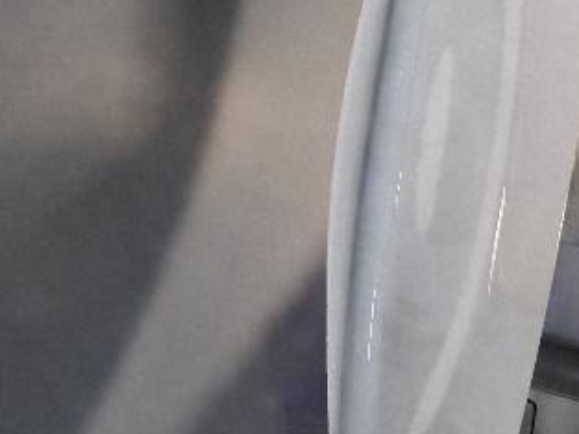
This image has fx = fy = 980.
The segment joining the white plate at (426, 187) and the spot at pixel (52, 180) has a length of 6.2 centimetres.
In this image, the depth of the spot at pixel (141, 344) is roughly 20.4 centimetres.
Relative to the camera, the white plate at (426, 187) sits at a depth of 16.7 centimetres.
Seen from the camera, the spot at pixel (78, 281) lies at a depth of 17.9 centimetres.
Going straight from the spot at pixel (370, 235) to the spot at pixel (459, 139) covers 10.4 centimetres.
The spot at pixel (52, 180) appears at a camera distance of 16.6 centimetres.
The spot at pixel (47, 373) lies at roughly 17.7 centimetres from the camera.
